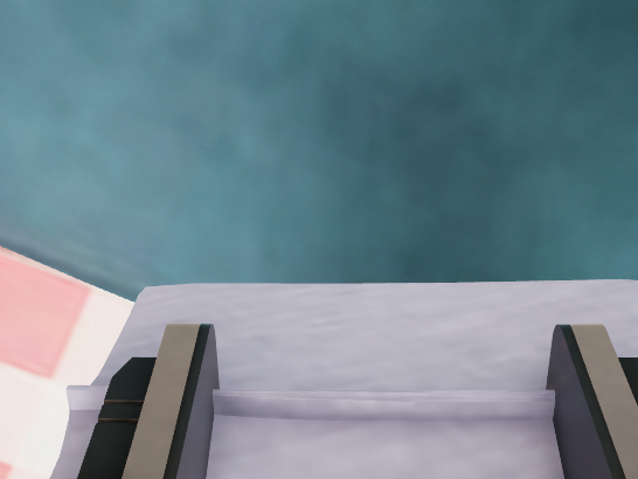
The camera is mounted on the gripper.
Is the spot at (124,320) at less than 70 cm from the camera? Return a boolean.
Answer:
true
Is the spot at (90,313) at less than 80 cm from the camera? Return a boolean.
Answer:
true
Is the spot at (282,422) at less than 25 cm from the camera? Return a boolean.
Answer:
true
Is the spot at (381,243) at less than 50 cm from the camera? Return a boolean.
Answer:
true
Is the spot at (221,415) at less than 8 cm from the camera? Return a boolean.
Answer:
false
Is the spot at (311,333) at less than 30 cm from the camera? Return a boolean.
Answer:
true
